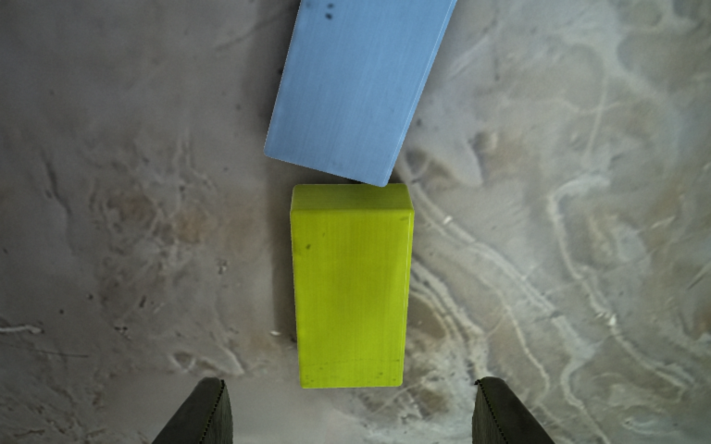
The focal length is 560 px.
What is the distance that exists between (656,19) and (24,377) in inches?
7.86

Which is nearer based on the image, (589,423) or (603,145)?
(603,145)

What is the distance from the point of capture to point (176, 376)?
0.17 meters

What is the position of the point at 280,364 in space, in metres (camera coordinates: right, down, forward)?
(-0.023, 0.045, 0.173)

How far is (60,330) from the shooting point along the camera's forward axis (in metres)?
0.16

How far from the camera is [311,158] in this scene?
0.399 ft

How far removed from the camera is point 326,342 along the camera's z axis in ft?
0.49

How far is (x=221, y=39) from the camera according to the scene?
0.405 feet

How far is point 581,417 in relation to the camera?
0.19m

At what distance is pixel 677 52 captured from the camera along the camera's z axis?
0.424ft

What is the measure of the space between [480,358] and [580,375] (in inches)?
1.37

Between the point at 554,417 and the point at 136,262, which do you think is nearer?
the point at 136,262

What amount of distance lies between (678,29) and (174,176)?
4.88 inches

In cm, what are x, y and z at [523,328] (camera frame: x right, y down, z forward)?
(5.1, 3.3, 17.0)

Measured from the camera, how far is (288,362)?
17.3 cm

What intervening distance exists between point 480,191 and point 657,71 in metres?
0.05

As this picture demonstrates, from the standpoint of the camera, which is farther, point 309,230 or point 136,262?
point 136,262
